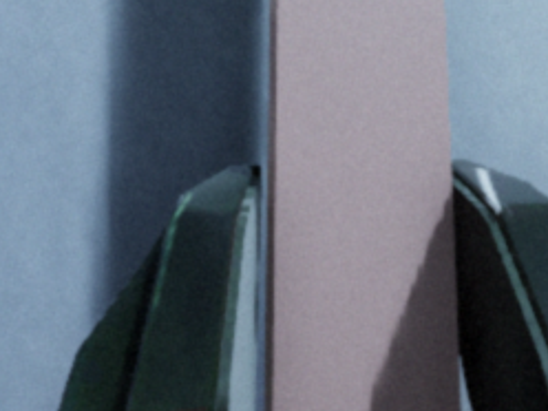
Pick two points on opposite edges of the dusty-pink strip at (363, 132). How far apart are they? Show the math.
Physical span ≈ 2.5 cm
Opposite edges: (267, 132), (450, 132)
Span in the image = 450 - 267 = 183 px
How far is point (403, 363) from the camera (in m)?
0.089
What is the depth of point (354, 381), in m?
0.088
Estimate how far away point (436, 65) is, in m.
0.100
